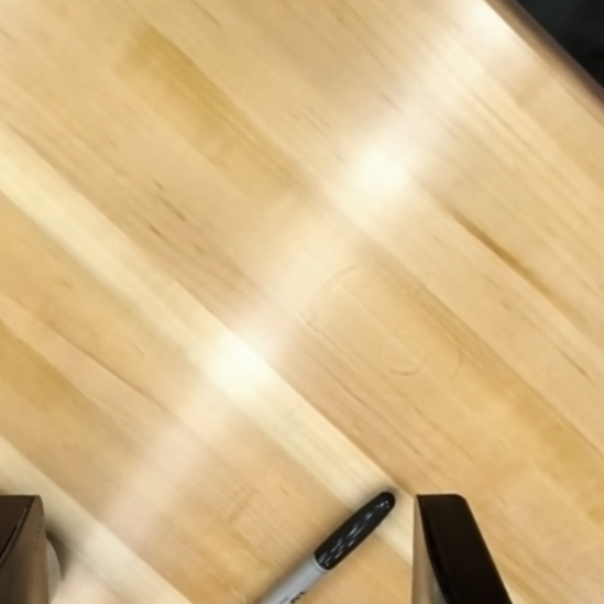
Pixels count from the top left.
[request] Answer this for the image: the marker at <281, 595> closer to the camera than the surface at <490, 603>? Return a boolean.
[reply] false
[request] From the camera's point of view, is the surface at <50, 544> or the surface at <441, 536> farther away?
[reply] the surface at <50, 544>
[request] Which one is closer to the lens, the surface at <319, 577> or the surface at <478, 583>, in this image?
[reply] the surface at <478, 583>
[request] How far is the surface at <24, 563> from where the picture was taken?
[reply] 4.8 in
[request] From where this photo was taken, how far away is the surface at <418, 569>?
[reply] 5.2 in
